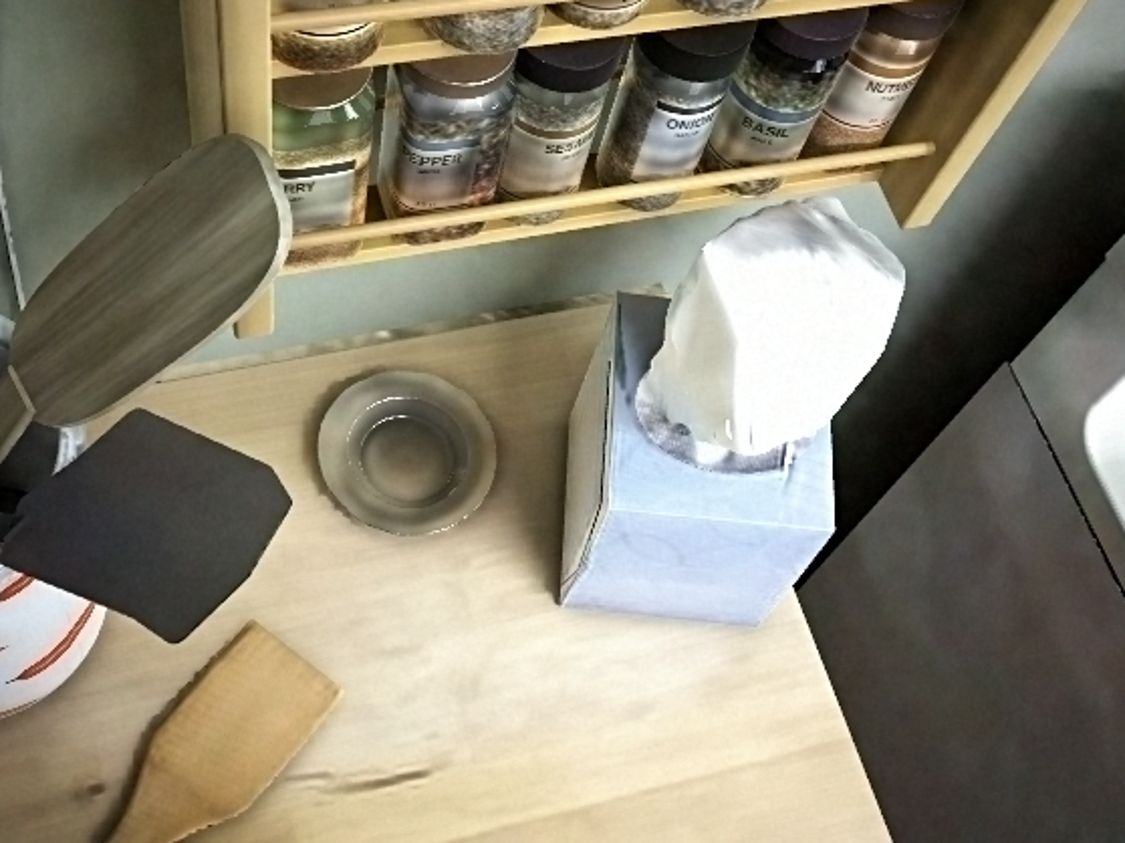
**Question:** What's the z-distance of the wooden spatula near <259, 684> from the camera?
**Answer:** 71.6 centimetres.

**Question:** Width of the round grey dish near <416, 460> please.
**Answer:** 9.6 centimetres.

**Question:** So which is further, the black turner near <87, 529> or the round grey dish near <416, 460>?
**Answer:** The round grey dish.

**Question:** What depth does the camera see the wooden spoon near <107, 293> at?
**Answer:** 53.4 centimetres.

